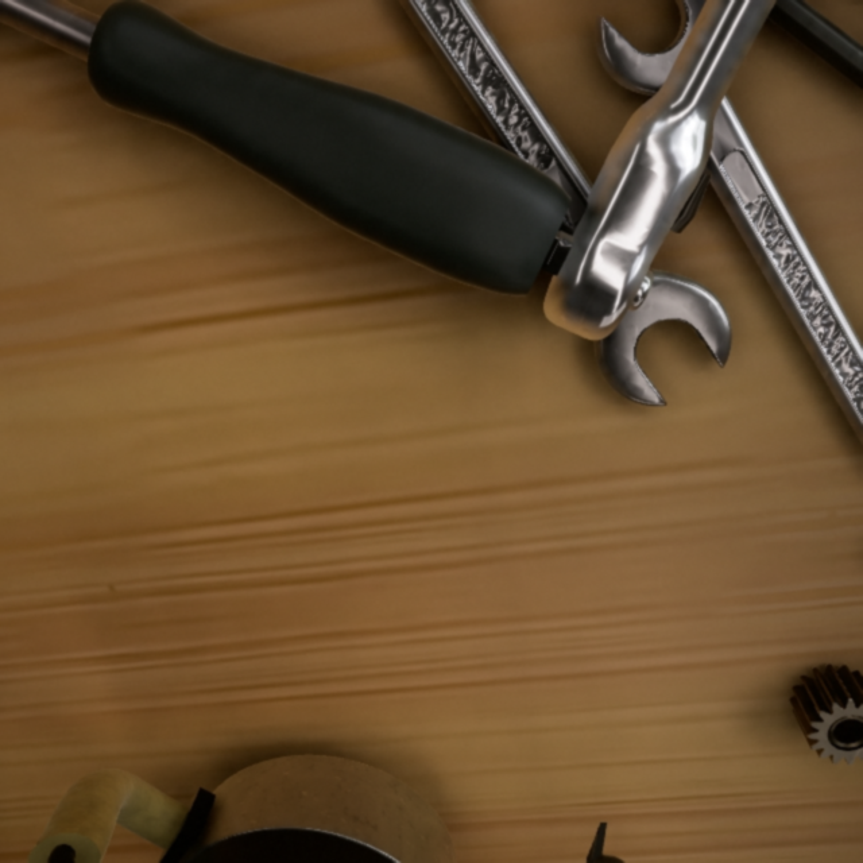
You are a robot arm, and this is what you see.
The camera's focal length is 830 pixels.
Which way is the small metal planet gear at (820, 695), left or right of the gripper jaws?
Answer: The lateral correction needed for the small metal planet gear at (820, 695) is to the right.
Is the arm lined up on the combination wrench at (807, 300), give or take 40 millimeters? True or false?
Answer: False.
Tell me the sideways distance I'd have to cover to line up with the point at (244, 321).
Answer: Measured sideways from the fingers, the position of the point at (244, 321) is 3.9 centimeters to the left.
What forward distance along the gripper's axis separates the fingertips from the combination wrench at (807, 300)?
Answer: The axial distance from the jaws to the combination wrench at (807, 300) is 9.4 centimeters.
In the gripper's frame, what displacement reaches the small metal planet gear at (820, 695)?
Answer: Measured from the fingertips in the end effector's frame, the small metal planet gear at (820, 695) lies 9.0 centimeters to the right, 4.8 centimeters down and 8.5 centimeters forward.
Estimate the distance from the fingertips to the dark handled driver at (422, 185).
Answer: From the fingertips, the distance to the dark handled driver at (422, 185) comes to 10.4 centimeters.
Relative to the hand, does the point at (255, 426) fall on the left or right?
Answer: The point at (255, 426) is positioned to the gripper's left.
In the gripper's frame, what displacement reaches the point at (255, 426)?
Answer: In the end effector's own frame, reaching the point at (255, 426) takes a move of 3.9 centimeters to the left, 1.1 centimeters up and 10.7 centimeters forward.
